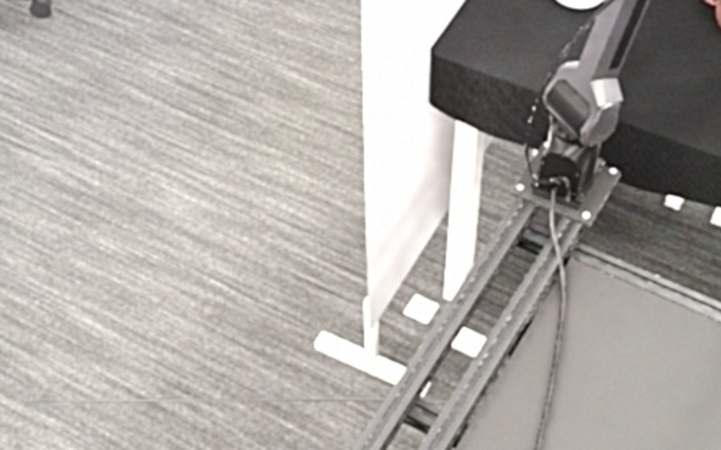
How far away from the viewer does the spot at (164,437) sit in meters? 2.41 metres
How far does the spot at (247,126) lie from the point of view of this shot in meters? 2.91 metres
Can you tell how far the spot at (435,350) is from the camera in meters? 1.69 metres
